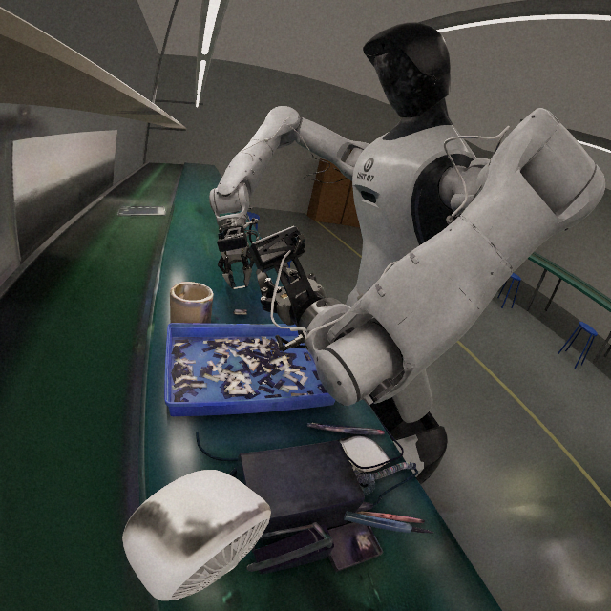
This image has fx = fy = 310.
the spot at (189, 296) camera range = 0.768 m
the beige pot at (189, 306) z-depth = 0.679 m
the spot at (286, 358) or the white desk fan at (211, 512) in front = the white desk fan at (211, 512)
